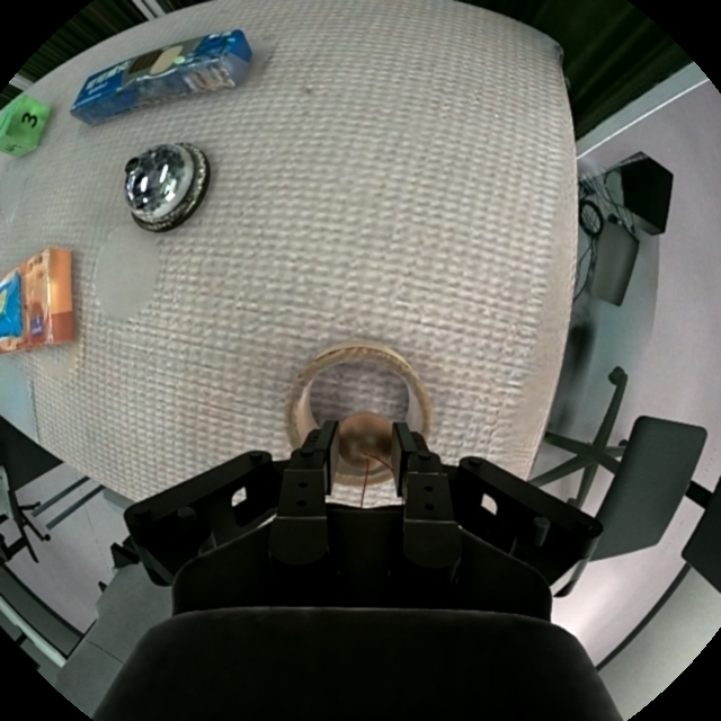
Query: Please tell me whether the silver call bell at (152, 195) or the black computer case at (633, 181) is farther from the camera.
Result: The black computer case.
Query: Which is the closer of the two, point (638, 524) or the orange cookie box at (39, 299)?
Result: The orange cookie box at (39, 299).
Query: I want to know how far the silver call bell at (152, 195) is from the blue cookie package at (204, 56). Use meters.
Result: ~0.139 meters.
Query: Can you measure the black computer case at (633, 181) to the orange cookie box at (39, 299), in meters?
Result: ~1.650 meters.
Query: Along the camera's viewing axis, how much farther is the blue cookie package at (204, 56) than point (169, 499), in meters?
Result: ~0.076 meters.
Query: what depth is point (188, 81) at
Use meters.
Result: ~0.167 meters.
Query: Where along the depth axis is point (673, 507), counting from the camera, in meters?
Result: ~0.535 meters.
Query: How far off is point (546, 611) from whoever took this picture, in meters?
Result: ~0.039 meters.
